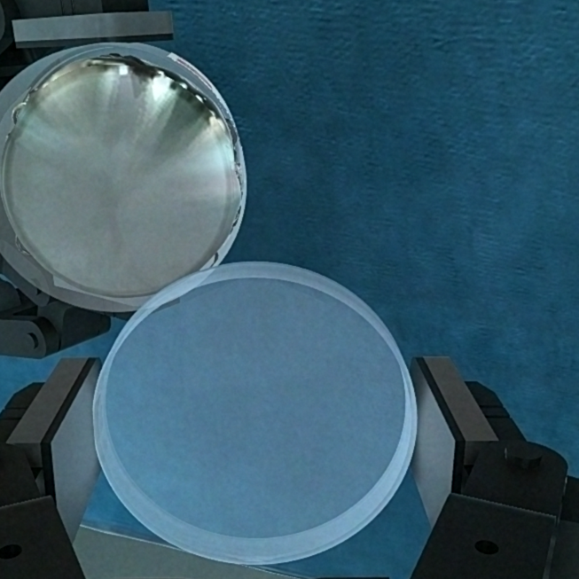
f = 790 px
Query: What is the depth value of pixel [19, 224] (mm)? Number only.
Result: 172
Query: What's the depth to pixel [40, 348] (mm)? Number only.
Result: 233
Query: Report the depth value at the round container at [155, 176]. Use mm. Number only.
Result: 172
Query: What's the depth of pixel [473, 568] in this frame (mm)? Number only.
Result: 79
